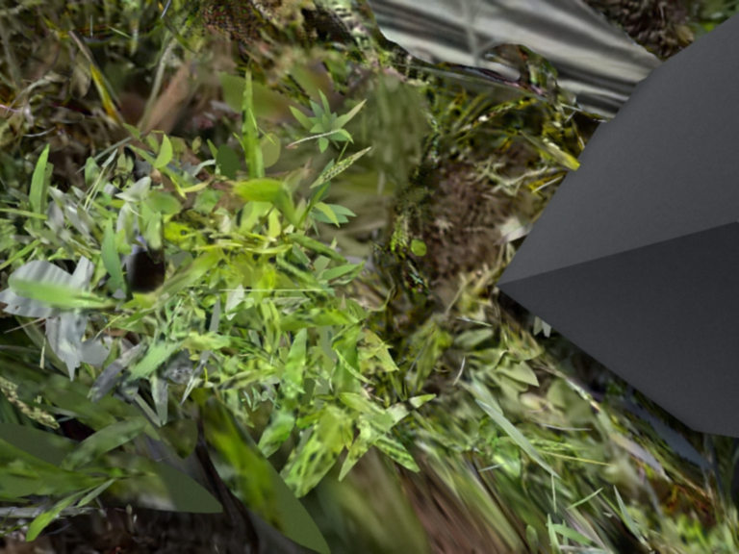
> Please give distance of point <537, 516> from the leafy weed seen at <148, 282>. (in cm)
21.9 centimeters
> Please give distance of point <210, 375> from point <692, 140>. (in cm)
23.1 centimeters
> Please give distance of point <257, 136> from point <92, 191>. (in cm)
8.8 centimeters
